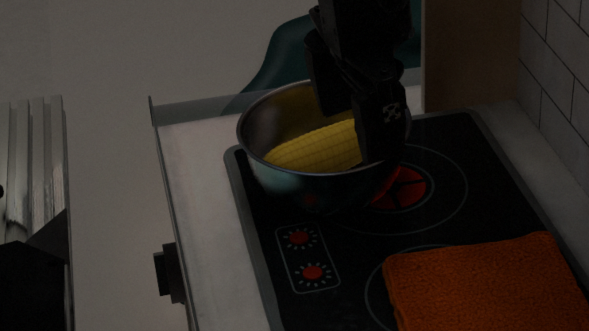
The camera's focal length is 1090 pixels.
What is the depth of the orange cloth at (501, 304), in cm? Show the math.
Actual size: about 11.0 cm
Opposite edges: (396, 321), (581, 292)
Apparent size = sqrt((581 - 396)^2 + (321 - 292)^2) = 187 px
Distance = focal length * actual size / apparent size = 1090 * 11.0 / 187 = 64.1 cm
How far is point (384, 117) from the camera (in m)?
0.599
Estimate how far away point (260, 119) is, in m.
0.755
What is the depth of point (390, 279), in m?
0.648
